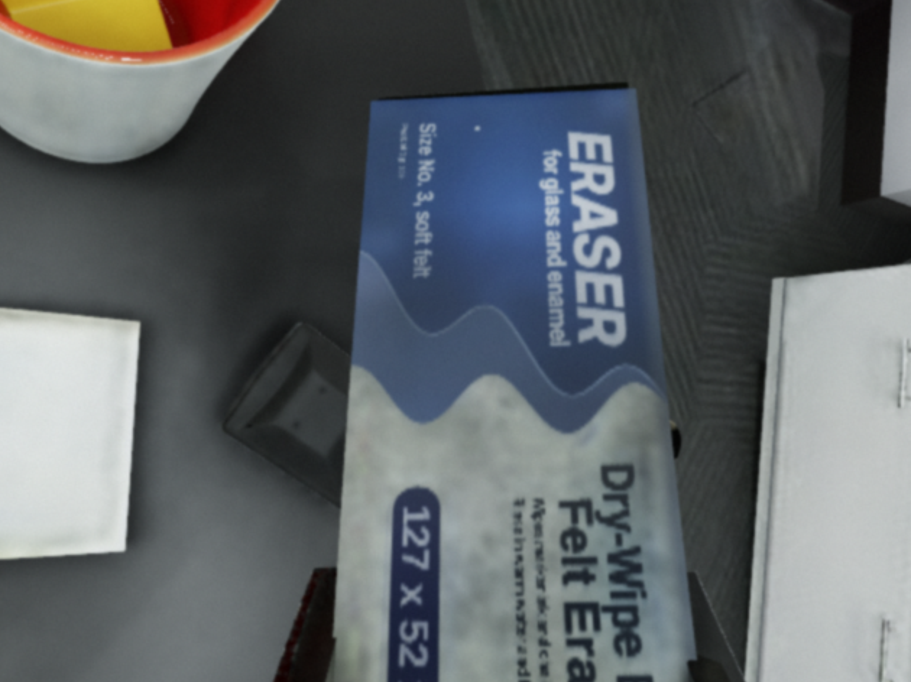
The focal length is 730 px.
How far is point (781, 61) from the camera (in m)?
1.674
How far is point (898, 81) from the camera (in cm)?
166.5
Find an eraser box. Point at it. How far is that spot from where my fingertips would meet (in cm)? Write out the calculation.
Where the fingertips would meet: pixel (503, 599), depth ≈ 12.6 cm
Eraser box: pixel (550, 422), depth ≈ 11.5 cm
Forward = object depth − fingertip depth = 11.5 − 12.6 = -1.1 cm
Right of the fingertips ≈ 0.7 cm
Down from the fingertips ≈ -3.2 cm
Distance = √(forward² + right² + down²) = √((-1.1)² + 0.7² + (-3.2)²) = 3.5 cm
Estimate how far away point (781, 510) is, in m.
1.556
